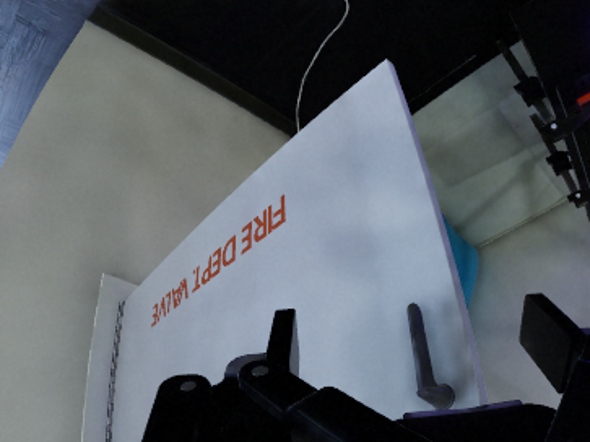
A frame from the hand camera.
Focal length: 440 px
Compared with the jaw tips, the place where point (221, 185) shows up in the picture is higher.
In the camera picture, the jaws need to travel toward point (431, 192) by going up.
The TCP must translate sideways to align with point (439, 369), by 1.5 inches right.
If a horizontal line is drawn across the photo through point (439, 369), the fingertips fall above it.
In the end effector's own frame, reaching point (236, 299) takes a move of 4.9 inches left, 4.7 inches down and 10.7 inches forward.
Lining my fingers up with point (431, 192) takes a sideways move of 1.9 inches right.
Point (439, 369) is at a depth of 10.2 inches.
